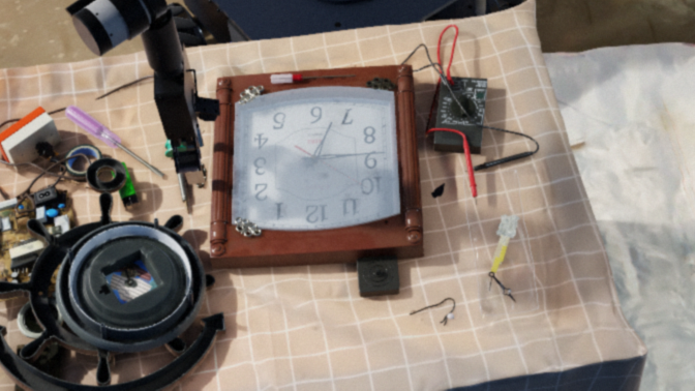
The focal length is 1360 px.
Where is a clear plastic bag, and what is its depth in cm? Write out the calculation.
Position in the image: (508, 265)
Edge pixels: (472, 246), (528, 238)
Span in pixels = √((528 − 472)² + (246 − 238)²) = 57 px
Actual span ≈ 7.8 cm
Distance from the camera = focal length × actual span / span in pixels = 1360 × 7.8 / 57 = 186.1 cm
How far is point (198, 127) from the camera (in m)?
1.868
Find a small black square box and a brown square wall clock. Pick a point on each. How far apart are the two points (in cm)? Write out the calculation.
Small black square box: pixel (382, 268), depth ≈ 187.2 cm
Brown square wall clock: pixel (305, 199), depth ≈ 191.9 cm
Offset across the image ≈ 14.3 cm
Depth offset = 191.9 − 187.2 = 4.7 cm
Straight-line distance = √(offset across the image² + depth offset²) = √(14.3² + 4.7²) = 15.1 cm
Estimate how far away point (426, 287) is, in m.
1.867
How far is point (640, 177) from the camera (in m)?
2.599
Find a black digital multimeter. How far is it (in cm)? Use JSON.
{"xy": [446, 118], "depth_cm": 200.5}
